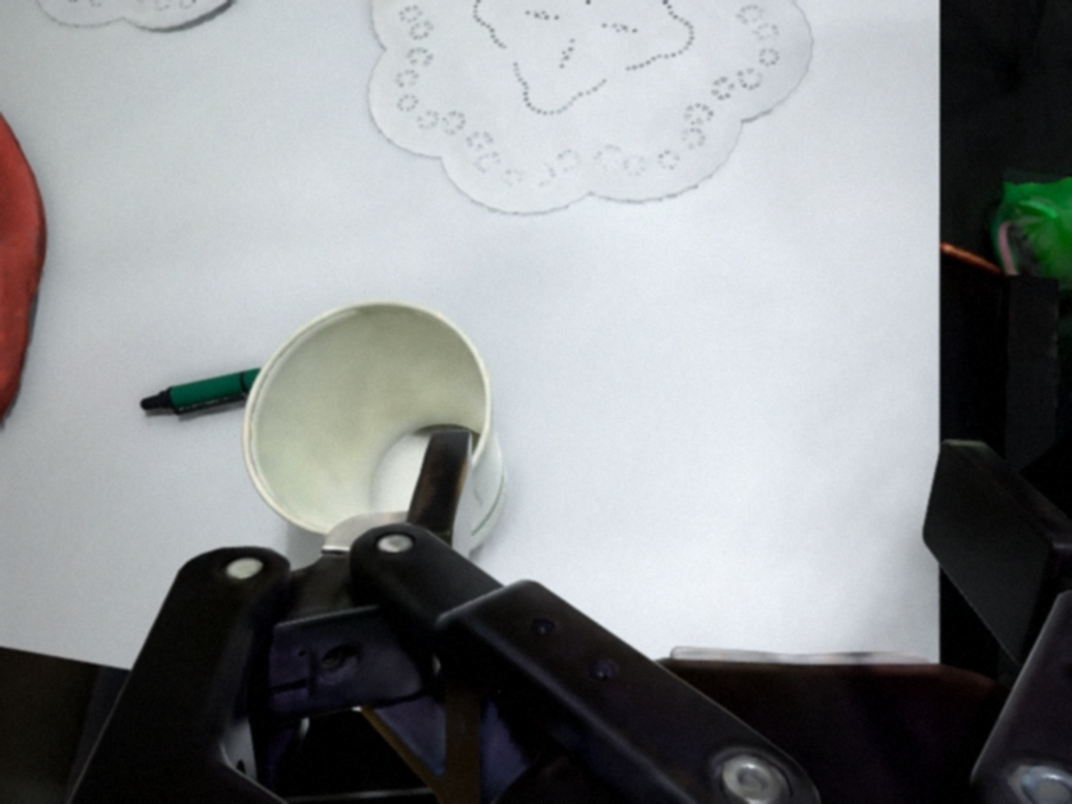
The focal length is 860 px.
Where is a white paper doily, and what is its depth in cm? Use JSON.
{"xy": [472, 64], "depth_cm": 48.2}
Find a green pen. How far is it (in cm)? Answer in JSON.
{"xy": [177, 397], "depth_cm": 42.2}
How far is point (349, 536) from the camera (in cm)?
12.6
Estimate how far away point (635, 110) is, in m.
0.455
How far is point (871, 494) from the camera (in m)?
0.368
